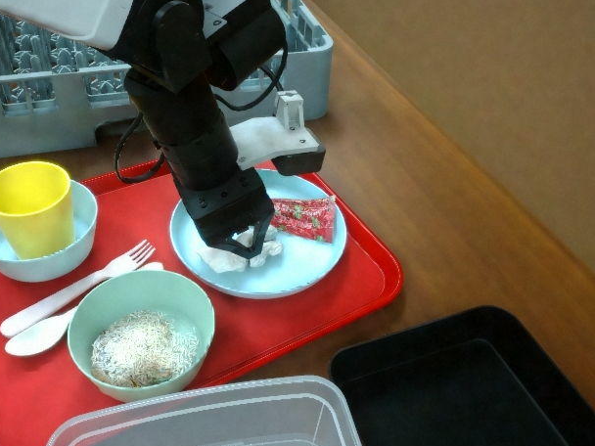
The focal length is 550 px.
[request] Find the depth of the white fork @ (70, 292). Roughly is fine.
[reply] about 51 cm
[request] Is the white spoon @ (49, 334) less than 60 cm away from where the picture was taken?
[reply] yes
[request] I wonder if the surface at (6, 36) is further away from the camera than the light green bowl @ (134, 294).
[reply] yes
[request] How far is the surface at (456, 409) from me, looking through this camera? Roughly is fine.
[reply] about 48 cm
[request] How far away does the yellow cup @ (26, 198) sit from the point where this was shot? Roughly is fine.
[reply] about 54 cm
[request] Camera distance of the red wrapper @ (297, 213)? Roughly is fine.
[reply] about 61 cm
